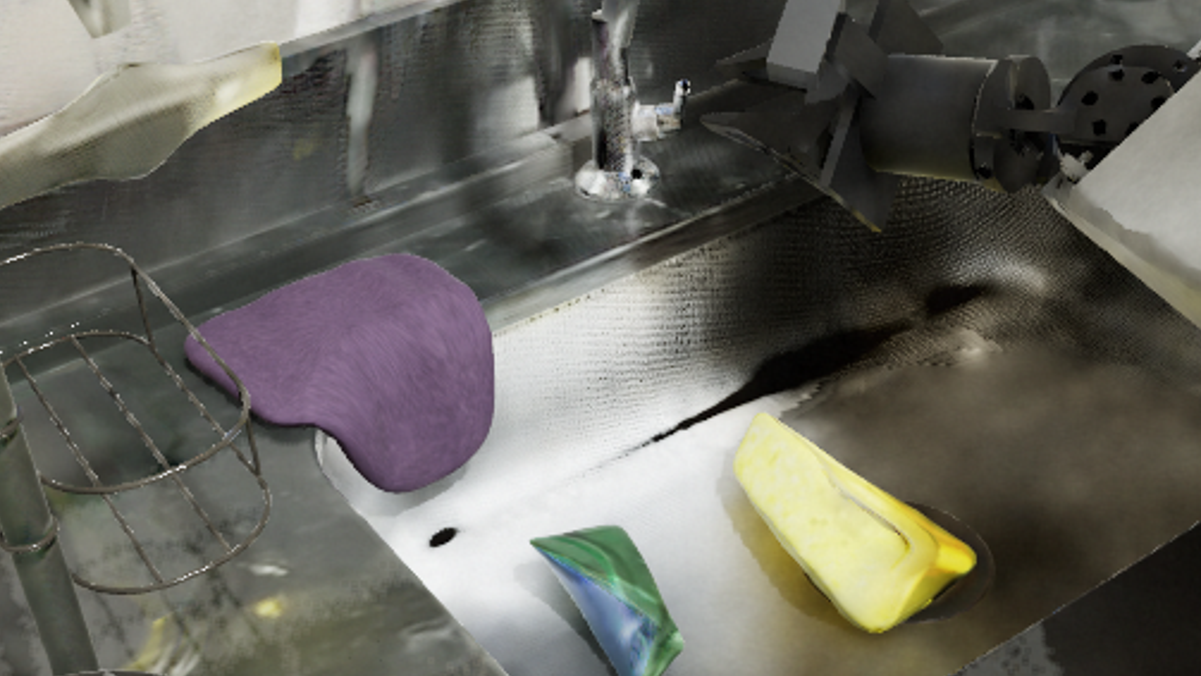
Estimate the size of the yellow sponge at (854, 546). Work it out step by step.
Real size: about 11.9 cm
Edges: (733, 466), (933, 599)
Apparent size = sqrt((933 - 733)^2 + (599 - 466)^2) = 240 px
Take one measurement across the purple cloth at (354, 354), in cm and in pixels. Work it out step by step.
Real size: about 12.5 cm
Edges: (319, 275), (414, 489)
Apparent size = sqrt((414 - 319)^2 + (489 - 275)^2) = 234 px
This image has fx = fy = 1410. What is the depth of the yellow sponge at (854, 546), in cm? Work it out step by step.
Distance from the camera = focal length * real size / apparent size = 1410 * 11.9 / 240 = 69.9 cm
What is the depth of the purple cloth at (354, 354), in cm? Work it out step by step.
Distance from the camera = focal length * real size / apparent size = 1410 * 12.5 / 234 = 75.3 cm
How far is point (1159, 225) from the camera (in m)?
0.498
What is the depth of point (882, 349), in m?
0.864
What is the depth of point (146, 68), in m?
0.395
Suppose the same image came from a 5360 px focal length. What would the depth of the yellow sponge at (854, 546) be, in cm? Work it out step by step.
Distance from the camera = focal length * real size / apparent size = 5360 * 11.9 / 240 = 265.8 cm
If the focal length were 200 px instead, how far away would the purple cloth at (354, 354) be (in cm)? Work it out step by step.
Distance from the camera = focal length * real size / apparent size = 200 * 12.5 / 234 = 10.7 cm
